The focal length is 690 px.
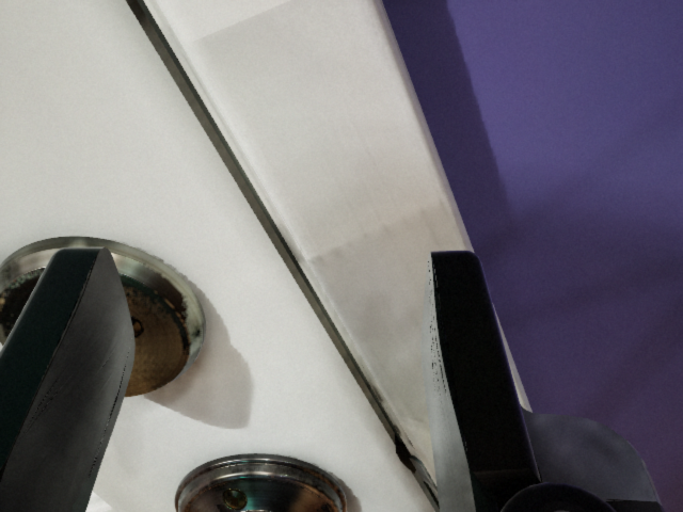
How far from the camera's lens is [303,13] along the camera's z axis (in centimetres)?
13.0

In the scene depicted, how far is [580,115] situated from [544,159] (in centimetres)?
1.4

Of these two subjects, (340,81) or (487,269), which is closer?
(340,81)

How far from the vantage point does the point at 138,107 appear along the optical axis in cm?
16.4

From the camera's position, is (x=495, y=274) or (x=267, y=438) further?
(x=267, y=438)

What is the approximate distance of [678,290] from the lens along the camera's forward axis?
203 mm

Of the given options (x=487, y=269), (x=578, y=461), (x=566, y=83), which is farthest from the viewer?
(x=487, y=269)

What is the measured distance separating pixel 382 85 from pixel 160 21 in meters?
0.051

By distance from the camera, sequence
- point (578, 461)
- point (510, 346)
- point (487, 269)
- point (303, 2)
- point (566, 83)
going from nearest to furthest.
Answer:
point (578, 461) < point (303, 2) < point (566, 83) < point (487, 269) < point (510, 346)

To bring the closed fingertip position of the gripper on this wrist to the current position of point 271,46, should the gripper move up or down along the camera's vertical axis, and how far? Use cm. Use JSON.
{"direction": "up", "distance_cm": 4.6}

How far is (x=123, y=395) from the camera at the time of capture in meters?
0.100

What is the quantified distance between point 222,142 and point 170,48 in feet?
0.086

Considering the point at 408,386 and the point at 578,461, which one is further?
the point at 408,386

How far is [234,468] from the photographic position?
0.827 ft

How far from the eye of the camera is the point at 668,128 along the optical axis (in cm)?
16.8

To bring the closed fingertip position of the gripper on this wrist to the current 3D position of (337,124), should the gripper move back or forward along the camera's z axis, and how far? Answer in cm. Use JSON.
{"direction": "forward", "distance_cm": 4.4}

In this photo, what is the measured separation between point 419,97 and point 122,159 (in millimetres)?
76

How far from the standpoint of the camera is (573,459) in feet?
0.224

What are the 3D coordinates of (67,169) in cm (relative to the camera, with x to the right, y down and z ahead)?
(-7.0, -2.2, 17.4)

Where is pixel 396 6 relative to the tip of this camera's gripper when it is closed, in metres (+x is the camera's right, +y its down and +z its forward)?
(0.022, -0.059, 0.047)

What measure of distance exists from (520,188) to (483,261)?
26 mm

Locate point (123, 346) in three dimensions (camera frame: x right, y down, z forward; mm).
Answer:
(-31, 13, 99)

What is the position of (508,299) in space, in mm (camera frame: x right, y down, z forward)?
(50, 13, 204)

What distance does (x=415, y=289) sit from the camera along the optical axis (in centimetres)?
17.6

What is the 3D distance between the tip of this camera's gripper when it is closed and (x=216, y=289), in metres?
0.104

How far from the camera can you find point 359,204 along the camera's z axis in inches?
6.25

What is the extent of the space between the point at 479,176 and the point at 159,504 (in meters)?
0.191
